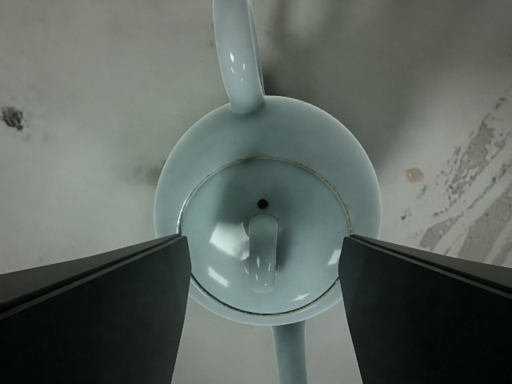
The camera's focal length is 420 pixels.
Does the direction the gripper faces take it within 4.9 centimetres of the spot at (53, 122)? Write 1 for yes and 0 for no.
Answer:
0
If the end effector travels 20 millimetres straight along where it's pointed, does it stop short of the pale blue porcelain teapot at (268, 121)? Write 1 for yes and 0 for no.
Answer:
1
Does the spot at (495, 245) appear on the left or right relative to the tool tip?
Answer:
right
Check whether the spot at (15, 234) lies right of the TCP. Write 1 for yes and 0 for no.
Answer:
0
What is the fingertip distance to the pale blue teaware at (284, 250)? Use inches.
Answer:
about 0.6 inches
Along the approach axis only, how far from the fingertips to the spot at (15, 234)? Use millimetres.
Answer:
about 72 millimetres
